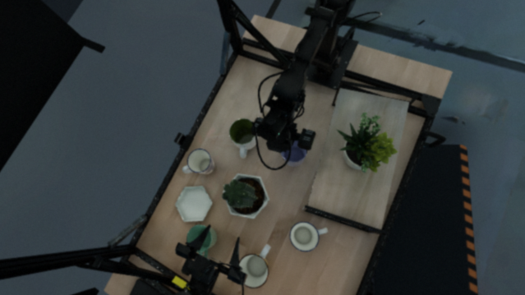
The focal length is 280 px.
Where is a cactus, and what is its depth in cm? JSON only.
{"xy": [239, 201], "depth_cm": 72.6}
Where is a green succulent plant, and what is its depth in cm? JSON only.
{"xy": [374, 149], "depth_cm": 71.4}
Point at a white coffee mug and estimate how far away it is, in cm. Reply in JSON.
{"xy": [308, 236], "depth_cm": 93.2}
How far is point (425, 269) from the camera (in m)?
1.454
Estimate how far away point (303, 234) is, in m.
0.936
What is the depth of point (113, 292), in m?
1.021
